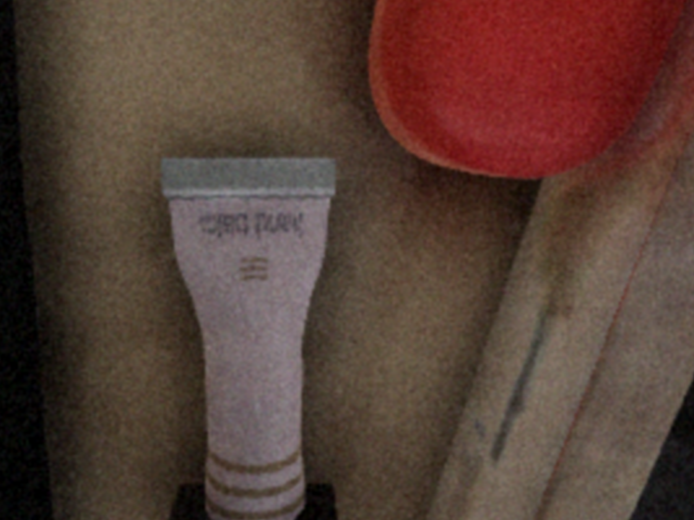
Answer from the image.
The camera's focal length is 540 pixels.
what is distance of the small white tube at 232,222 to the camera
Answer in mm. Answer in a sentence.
In this image, the depth of the small white tube at 232,222 is roughly 76 millimeters.
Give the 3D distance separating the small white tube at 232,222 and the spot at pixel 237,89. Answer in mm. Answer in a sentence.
Between the small white tube at 232,222 and the spot at pixel 237,89, the distance is 26 millimeters.
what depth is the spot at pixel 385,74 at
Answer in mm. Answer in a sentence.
From the viewpoint of this photo, the spot at pixel 385,74 is 74 millimeters away.
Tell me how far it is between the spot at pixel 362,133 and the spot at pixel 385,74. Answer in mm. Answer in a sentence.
A straight line from the spot at pixel 362,133 to the spot at pixel 385,74 would be 19 millimeters long.
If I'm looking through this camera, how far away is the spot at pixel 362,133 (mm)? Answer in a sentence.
Measured from the camera, the spot at pixel 362,133 is 92 millimeters away.
